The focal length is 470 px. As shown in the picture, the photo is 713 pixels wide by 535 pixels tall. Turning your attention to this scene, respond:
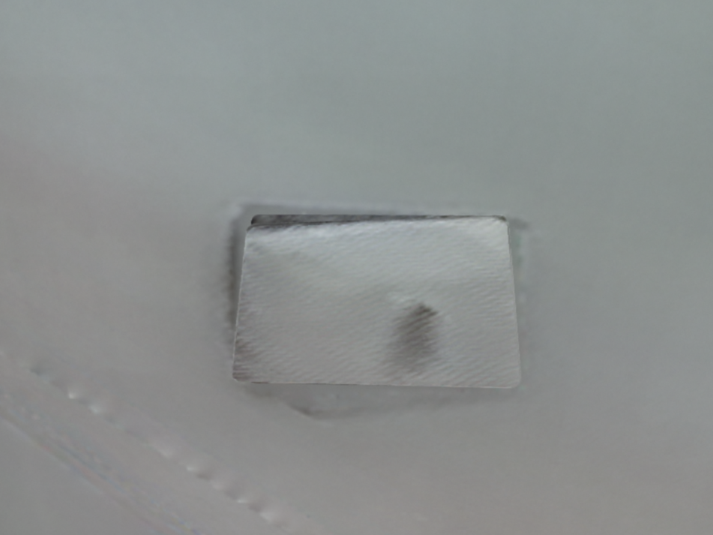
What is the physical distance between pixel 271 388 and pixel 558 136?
0.159 meters

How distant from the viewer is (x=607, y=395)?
21.1cm

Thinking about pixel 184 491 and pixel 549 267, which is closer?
pixel 549 267

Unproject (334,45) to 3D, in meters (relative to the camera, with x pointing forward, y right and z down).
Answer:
(0.166, -0.008, -0.078)

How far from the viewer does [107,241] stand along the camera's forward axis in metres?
0.196

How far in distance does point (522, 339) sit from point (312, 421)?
0.103 meters

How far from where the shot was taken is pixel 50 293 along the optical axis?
0.675ft

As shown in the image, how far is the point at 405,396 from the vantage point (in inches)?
8.50

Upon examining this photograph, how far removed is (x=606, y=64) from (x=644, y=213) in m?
0.057

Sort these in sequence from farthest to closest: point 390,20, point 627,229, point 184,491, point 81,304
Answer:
point 184,491 → point 81,304 → point 627,229 → point 390,20

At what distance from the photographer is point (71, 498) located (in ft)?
0.817

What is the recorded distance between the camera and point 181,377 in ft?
0.716

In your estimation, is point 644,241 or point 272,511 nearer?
point 644,241

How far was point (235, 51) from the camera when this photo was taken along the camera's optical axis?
0.168 metres

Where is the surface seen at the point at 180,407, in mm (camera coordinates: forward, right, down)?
(224, -84, 67)

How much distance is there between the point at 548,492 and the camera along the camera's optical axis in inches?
9.11

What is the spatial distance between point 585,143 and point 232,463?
21.3cm
